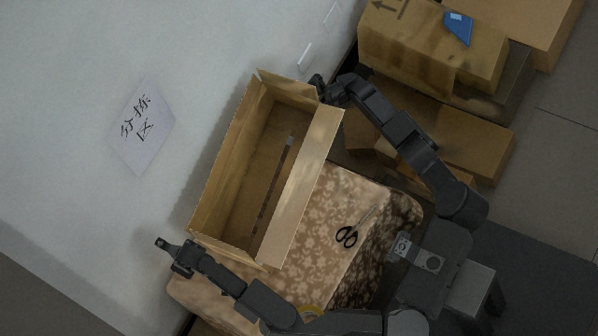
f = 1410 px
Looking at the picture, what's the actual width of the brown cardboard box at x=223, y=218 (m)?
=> 0.31 m.
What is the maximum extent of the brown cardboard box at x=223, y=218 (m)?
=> 0.57 m.
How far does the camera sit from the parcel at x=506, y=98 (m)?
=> 4.71 m.
